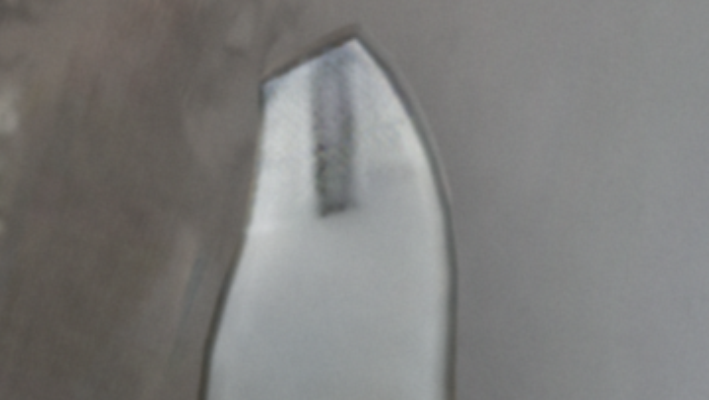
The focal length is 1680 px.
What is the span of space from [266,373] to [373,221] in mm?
18

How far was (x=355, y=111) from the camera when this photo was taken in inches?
6.19

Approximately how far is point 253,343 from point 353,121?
0.93 inches

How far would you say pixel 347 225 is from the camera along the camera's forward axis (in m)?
0.159

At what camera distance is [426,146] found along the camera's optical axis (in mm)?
159

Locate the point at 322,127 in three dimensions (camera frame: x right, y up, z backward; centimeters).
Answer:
(-0.3, 0.7, -15.8)

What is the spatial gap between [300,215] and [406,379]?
0.062ft

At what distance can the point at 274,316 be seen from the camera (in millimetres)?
161

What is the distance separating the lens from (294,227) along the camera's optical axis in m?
0.159

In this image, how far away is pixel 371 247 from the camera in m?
0.159

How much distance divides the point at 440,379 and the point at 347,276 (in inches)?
0.54

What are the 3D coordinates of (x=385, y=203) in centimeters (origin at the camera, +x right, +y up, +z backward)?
(0.3, 0.0, -15.8)

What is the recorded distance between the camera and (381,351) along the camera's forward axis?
0.529 ft

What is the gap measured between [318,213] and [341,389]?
0.69 inches

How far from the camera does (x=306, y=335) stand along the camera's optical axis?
0.161 meters

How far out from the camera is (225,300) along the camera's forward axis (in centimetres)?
16.2

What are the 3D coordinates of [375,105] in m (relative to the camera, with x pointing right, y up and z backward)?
(0.002, 0.009, -0.157)
